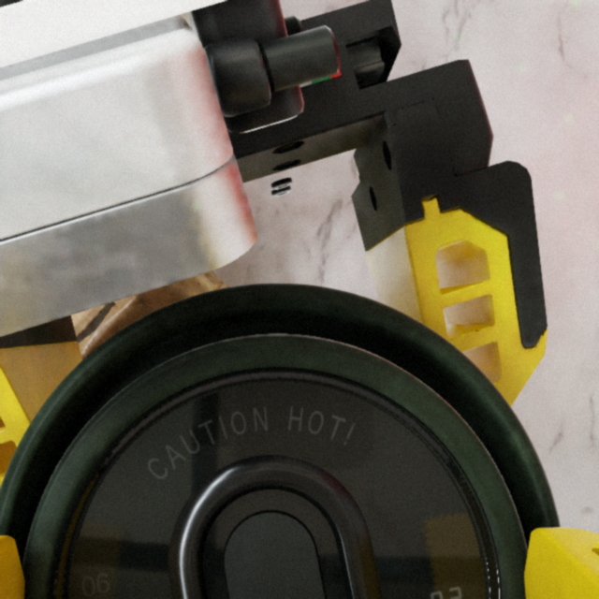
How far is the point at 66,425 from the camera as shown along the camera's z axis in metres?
0.114

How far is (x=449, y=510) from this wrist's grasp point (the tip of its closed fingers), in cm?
2.4

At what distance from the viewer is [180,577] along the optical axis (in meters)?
0.094

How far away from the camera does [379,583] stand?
9.5cm

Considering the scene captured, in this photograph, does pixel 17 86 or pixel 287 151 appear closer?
pixel 17 86

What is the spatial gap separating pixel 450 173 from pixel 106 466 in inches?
3.13

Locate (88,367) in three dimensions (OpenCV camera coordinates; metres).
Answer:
(-0.033, 0.011, 0.109)

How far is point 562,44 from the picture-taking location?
254 millimetres

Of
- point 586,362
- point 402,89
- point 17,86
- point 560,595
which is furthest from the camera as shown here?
point 586,362

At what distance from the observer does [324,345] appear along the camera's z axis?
99 mm

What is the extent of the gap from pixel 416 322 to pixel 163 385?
0.042 metres

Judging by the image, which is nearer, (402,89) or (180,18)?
(180,18)

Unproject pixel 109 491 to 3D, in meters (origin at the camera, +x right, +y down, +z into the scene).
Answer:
(-0.026, 0.027, 0.096)

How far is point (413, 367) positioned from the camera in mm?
118

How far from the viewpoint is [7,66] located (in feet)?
0.234

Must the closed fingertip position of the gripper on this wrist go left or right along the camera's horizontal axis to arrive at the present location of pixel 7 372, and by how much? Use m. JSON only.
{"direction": "left", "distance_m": 0.052}

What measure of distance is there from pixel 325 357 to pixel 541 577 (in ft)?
0.131

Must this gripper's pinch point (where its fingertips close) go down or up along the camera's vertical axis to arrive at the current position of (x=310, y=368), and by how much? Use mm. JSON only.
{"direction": "up", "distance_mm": 24}

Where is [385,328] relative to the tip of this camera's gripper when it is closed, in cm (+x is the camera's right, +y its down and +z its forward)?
(1.7, -2.9, 1.7)

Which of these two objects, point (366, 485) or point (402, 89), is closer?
point (366, 485)

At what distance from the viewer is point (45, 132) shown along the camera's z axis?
6.4 cm

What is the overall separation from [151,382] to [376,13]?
81 mm

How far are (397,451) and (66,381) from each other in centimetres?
5.2

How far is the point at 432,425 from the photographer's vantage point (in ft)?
0.322

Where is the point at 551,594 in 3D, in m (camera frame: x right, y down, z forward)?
(0.031, 0.037, 0.086)

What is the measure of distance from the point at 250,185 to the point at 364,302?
0.142m

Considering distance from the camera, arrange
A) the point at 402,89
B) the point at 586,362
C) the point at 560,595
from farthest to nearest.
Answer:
the point at 586,362, the point at 402,89, the point at 560,595
